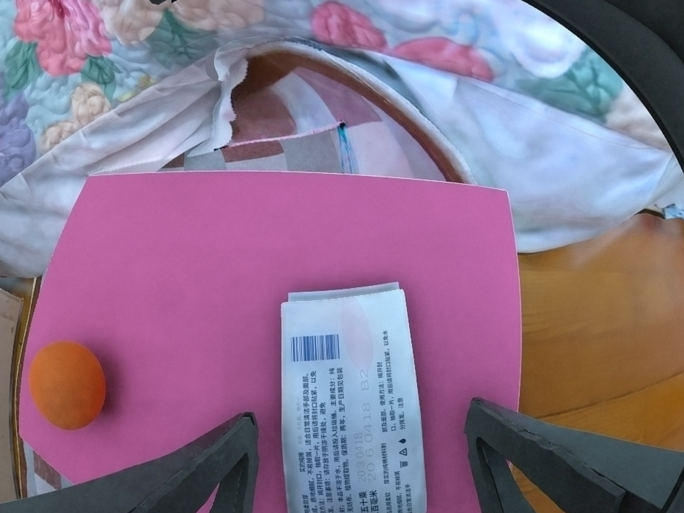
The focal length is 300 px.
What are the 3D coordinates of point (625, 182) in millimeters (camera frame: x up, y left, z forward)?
(52, -194, 133)

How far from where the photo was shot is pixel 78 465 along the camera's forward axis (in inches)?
3.40

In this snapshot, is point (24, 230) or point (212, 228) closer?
point (212, 228)

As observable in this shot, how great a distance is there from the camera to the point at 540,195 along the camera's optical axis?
170mm

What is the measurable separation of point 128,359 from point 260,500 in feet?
0.293

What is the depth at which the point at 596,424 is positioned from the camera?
0.177m

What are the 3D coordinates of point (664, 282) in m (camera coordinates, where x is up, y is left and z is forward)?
(-0.032, -0.427, 0.224)

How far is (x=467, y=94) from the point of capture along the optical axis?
0.141 m

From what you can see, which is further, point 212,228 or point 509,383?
point 212,228

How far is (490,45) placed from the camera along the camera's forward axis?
0.341ft

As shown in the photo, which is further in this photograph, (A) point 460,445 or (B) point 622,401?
(B) point 622,401

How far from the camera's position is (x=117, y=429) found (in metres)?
0.098

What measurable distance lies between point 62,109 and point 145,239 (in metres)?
0.218

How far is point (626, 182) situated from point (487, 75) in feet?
0.414

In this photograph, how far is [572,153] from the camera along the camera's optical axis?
135 mm

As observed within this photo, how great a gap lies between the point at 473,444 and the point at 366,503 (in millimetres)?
38

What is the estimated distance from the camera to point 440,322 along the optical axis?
0.379 ft
